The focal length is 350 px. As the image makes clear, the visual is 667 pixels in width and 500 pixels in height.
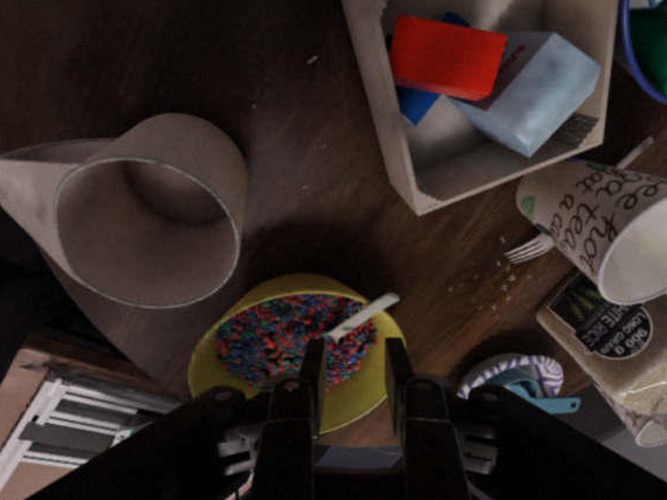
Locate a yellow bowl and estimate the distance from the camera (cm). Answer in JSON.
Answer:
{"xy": [208, 364], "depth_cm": 28.9}

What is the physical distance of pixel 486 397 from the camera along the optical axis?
0.313 feet

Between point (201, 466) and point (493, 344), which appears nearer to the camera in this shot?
point (201, 466)

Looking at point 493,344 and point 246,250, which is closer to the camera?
point 246,250

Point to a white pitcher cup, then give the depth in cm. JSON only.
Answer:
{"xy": [114, 194], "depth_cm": 21.8}

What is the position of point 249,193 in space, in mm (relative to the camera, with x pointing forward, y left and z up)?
(268, 63, 42)

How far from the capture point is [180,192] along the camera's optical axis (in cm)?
24.9

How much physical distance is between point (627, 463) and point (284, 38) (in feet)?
0.820

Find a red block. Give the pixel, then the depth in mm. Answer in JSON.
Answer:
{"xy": [421, 41], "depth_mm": 182}

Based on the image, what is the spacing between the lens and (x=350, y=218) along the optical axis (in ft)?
0.958

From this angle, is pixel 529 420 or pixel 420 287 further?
pixel 420 287

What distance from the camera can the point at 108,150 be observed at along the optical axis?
0.155 m

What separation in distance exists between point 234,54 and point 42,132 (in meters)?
0.129

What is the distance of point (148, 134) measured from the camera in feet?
0.580

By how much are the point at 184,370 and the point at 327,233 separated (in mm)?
203

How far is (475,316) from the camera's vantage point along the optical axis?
1.250ft

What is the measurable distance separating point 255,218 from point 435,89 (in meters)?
0.159

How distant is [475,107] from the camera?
0.213 metres

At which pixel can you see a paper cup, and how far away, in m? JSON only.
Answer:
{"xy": [604, 228], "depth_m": 0.211}

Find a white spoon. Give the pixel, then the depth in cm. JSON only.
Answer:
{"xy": [350, 326], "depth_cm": 27.7}

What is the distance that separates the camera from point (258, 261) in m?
0.299

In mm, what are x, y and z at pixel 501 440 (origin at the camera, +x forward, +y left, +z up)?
(94, -48, -54)
